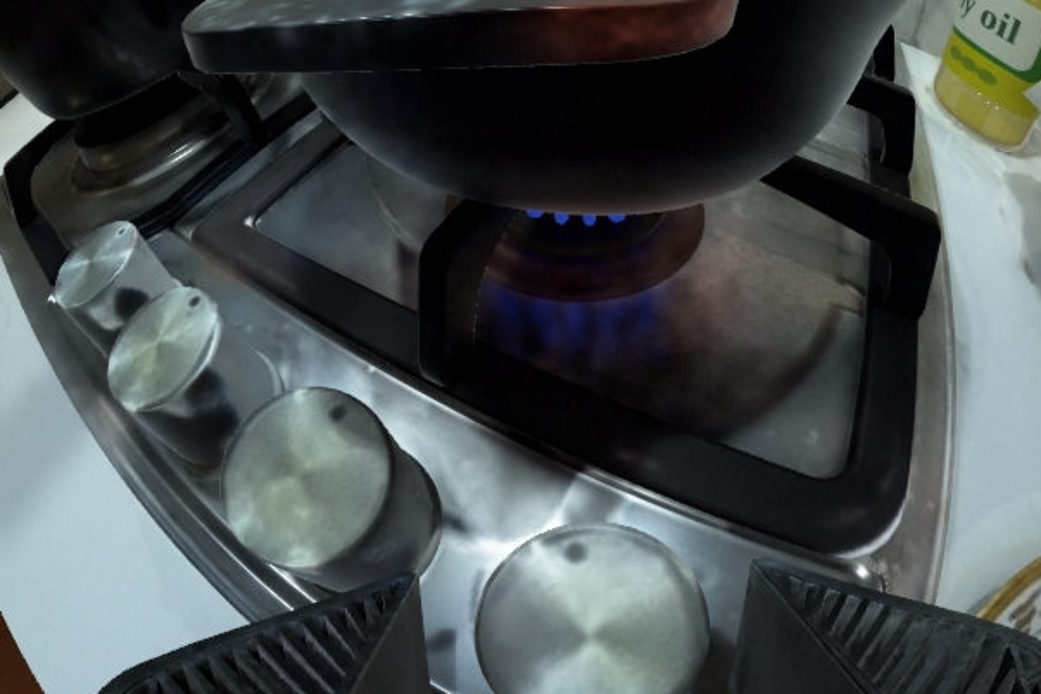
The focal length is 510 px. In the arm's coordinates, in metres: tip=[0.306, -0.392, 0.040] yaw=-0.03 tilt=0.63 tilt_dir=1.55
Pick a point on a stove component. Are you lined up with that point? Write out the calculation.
Stove component: pixel (762, 496)
Where the gripper would land if lowered vertically: (575, 635)
Gap right in the picture: about 0.045 m
Gap up in the picture: about 0.029 m
Picture right, in the arm's axes = (cos(yaw), sin(yaw)) = (cos(-0.03), sin(-0.03)) = (1.000, -0.030)
Picture up, in the arm's axes = (-sin(yaw), cos(yaw)) = (0.030, 1.000)
Move = gap right * picture right + gap up * picture up = 0.045 * (1.000, -0.030) + 0.029 * (0.030, 1.000) = (0.046, 0.028) m
Target = tip + move = (0.306, -0.392) + (0.046, 0.028) = (0.352, -0.364) m
Length of the move = sqrt(0.046^2 + 0.028^2) = 0.054 m
Lined up (within 0.02 m)? 0.054 >= 0.02, so no
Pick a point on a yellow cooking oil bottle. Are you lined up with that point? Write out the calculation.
Yellow cooking oil bottle: pixel (998, 7)
Where the gripper would land if lowered vertically: (575, 635)
Gap right in the picture: about 0.243 m
Gap up in the picture: about 0.230 m
Picture right, in the arm's axes = (cos(yaw), sin(yaw)) = (cos(-0.03), sin(-0.03)) = (1.000, -0.030)
Picture up, in the arm's axes = (-sin(yaw), cos(yaw)) = (0.030, 1.000)
Move = gap right * picture right + gap up * picture up = 0.243 * (1.000, -0.030) + 0.230 * (0.030, 1.000) = (0.250, 0.223) m
Target = tip + move = (0.306, -0.392) + (0.250, 0.223) = (0.556, -0.169) m
Length of the move = sqrt(0.250^2 + 0.223^2) = 0.335 m
Lined up (within 0.02 m)? 0.335 >= 0.02, so no
